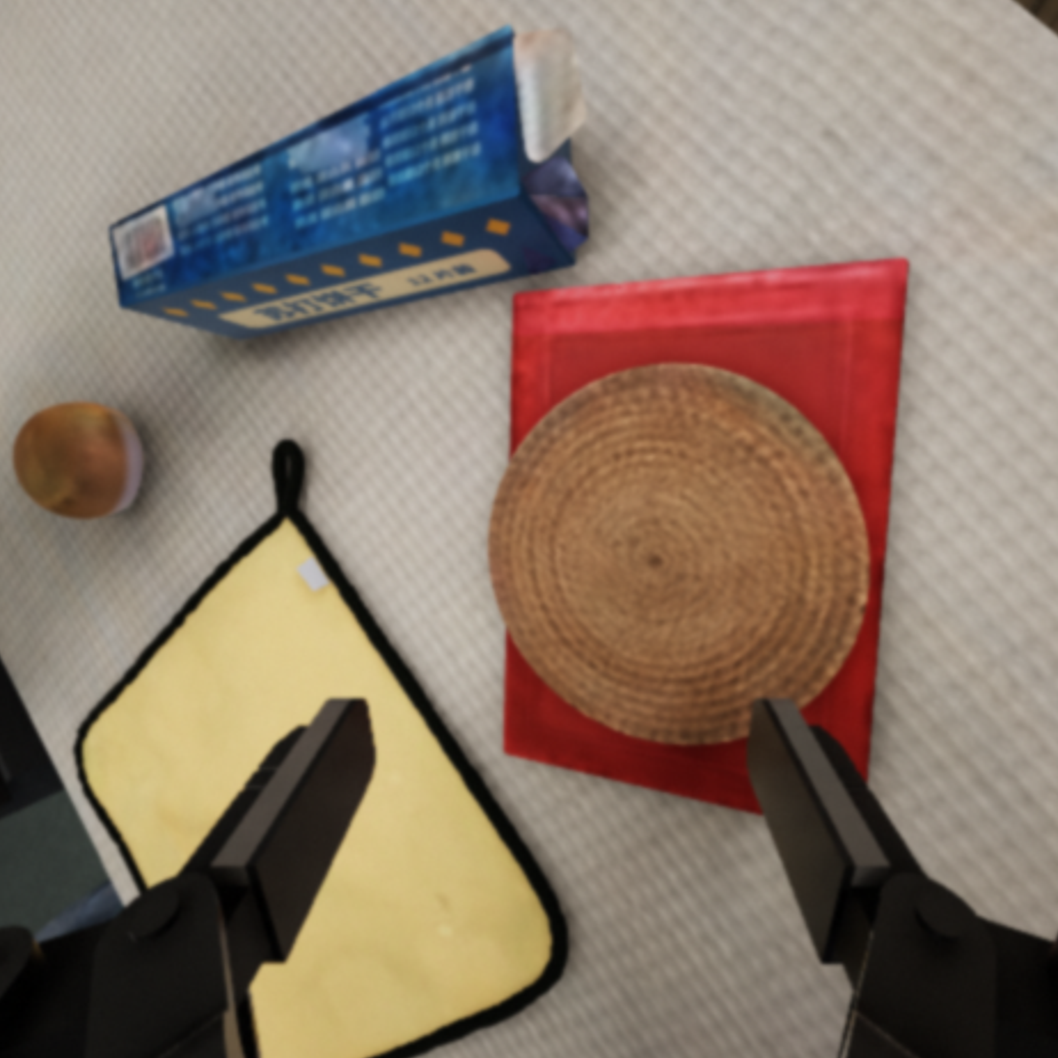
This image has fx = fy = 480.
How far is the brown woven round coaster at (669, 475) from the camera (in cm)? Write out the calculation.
Real span ≈ 15.5 cm
Edges: (511, 638), (844, 471)
Span in pixels = √((844 − 511)² + (638 − 471)²) = 373 px
Depth = focal length × real span / span in pixels = 480 × 15.5 / 373 = 19.9 cm
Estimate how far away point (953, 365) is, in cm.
17.6
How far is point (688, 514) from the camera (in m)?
0.194
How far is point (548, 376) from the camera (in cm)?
21.6
